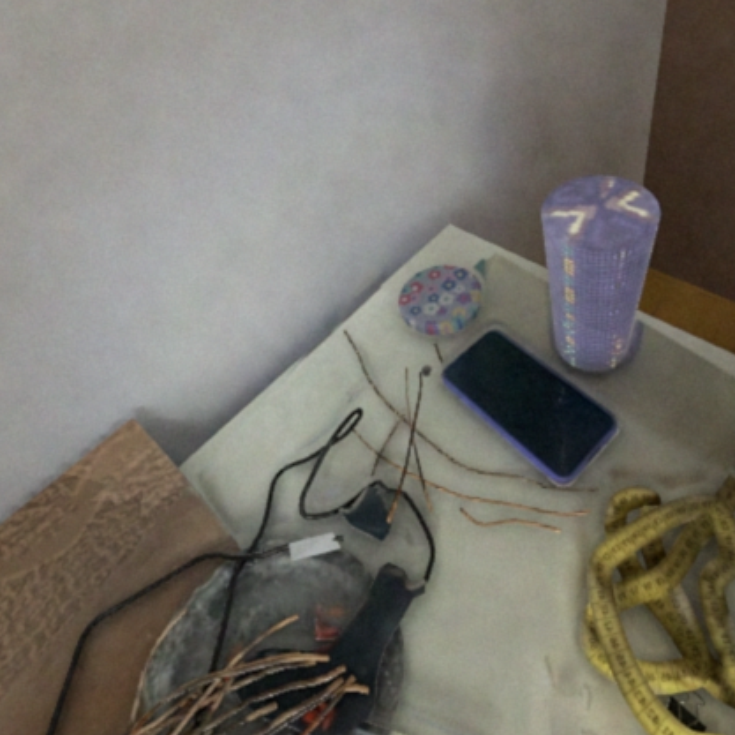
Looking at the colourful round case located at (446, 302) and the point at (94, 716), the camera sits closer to the point at (94, 716).
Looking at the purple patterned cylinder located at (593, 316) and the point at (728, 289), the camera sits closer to the purple patterned cylinder located at (593, 316).
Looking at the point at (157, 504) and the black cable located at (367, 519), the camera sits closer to the black cable located at (367, 519).
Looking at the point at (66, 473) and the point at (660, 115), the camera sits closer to the point at (66, 473).
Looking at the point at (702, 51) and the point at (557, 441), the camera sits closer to the point at (557, 441).
